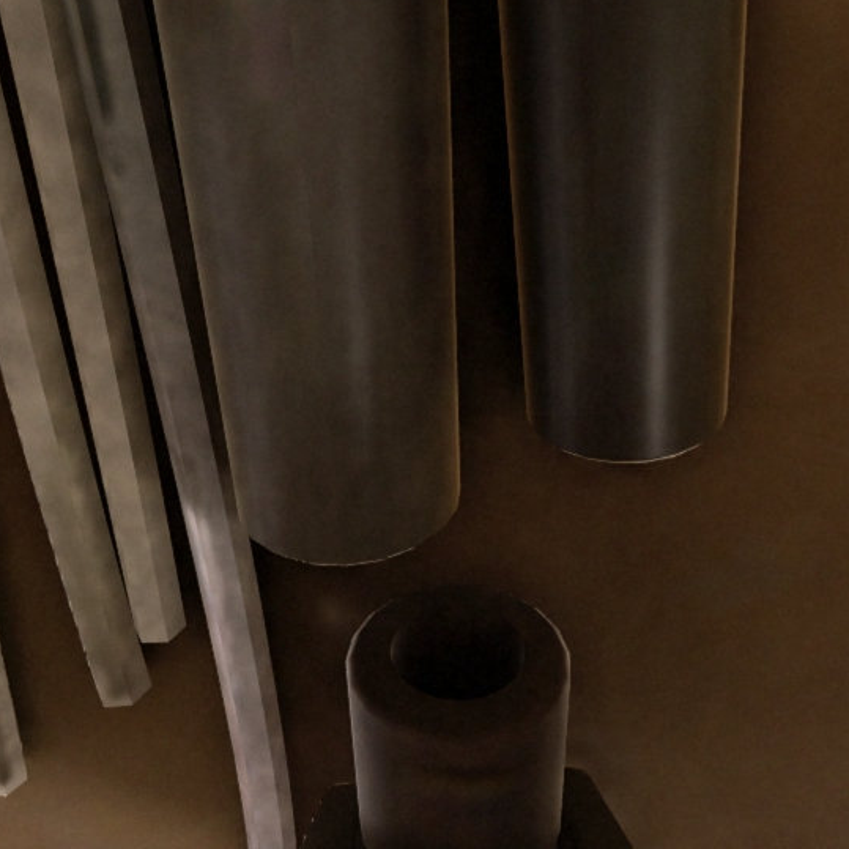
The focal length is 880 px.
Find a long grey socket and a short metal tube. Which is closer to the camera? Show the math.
Long grey socket: pixel (293, 145), depth ~ 5.6 cm
Short metal tube: pixel (489, 654), depth ~ 8.2 cm
Depths: 5.6 < 8.2
Answer: long grey socket
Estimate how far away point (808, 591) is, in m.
0.099
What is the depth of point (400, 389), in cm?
6.6
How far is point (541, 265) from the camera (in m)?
0.068
